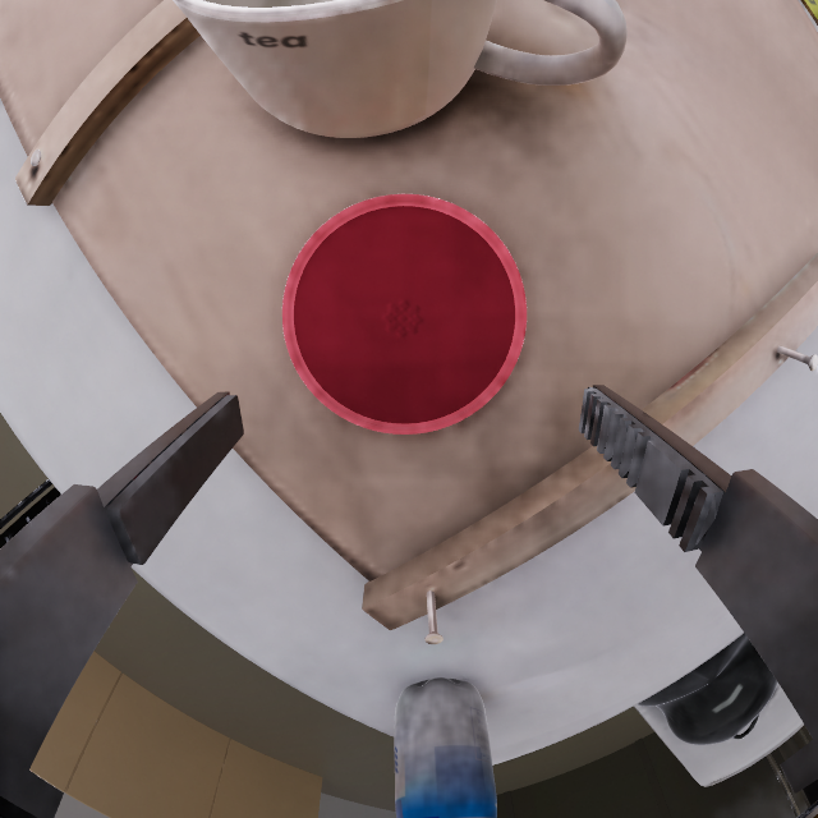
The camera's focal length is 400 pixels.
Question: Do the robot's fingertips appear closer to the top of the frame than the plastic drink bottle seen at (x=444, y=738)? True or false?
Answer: True.

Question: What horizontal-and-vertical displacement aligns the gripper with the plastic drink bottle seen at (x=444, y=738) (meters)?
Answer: 0.020 m right / 0.216 m down.

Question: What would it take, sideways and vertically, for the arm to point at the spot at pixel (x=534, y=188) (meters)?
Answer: 0.047 m right / 0.068 m up.

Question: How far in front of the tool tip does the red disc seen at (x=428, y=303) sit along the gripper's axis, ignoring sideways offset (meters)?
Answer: 0.051 m.

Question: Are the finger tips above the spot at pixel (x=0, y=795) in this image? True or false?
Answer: True.

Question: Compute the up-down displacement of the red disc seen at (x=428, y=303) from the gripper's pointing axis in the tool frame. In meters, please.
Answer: 0.022 m up.

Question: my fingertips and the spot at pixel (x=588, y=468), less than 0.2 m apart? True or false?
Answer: True.

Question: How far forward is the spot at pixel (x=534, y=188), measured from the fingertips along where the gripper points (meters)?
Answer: 0.054 m.

